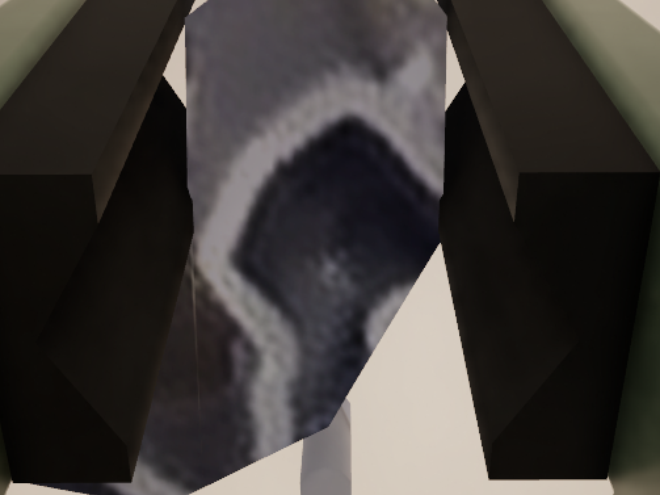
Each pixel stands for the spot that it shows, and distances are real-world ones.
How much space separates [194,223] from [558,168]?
47mm

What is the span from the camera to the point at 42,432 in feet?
0.203

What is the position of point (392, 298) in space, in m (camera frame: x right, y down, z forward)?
(0.006, 0.005, 0.096)

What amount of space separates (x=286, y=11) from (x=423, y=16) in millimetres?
12

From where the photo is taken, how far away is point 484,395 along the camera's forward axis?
6.6cm

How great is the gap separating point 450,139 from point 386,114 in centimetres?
1.0

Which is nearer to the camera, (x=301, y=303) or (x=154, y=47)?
(x=154, y=47)

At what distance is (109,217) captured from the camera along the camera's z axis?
0.248 ft

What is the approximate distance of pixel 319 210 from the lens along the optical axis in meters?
0.094

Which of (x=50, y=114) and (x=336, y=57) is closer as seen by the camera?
(x=50, y=114)

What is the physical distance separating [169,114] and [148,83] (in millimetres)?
28

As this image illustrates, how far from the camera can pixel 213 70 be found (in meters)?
0.089

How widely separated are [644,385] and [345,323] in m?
0.044

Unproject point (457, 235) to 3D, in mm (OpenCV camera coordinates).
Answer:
(11, -1, 85)

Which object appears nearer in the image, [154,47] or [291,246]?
[154,47]

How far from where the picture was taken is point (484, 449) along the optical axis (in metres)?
0.065

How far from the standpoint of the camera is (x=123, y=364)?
6.7 centimetres

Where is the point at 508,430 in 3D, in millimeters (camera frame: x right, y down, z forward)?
(11, 11, 62)

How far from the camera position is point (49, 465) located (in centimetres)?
6.3

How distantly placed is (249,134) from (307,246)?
12mm

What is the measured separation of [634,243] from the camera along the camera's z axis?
0.183 ft
